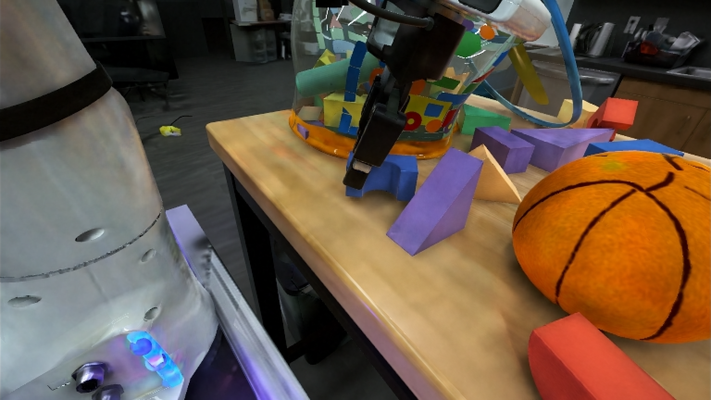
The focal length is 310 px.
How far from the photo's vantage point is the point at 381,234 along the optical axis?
29.7 centimetres

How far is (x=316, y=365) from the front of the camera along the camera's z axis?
120.4 centimetres

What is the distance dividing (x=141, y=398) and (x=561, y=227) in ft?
1.102

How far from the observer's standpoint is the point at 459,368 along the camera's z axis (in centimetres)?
19.2

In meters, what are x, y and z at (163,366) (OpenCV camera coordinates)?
(-0.147, 0.127, 0.237)

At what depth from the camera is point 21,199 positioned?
0.509 feet

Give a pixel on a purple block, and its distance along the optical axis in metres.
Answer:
(427, 223), 0.275 metres

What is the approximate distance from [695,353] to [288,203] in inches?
13.42

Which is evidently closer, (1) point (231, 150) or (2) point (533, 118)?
(1) point (231, 150)

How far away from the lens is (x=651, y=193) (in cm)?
17.6

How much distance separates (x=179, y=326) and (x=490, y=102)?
2.324ft

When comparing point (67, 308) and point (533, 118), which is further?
point (533, 118)

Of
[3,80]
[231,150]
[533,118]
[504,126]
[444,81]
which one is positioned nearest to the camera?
[3,80]

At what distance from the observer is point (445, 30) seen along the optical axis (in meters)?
0.232

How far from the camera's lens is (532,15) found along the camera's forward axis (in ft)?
0.640

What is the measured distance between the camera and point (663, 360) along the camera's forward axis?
7.88 inches

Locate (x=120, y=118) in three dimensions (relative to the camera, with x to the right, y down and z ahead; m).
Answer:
(-0.142, -0.050, 0.188)

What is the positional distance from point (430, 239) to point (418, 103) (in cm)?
19.6
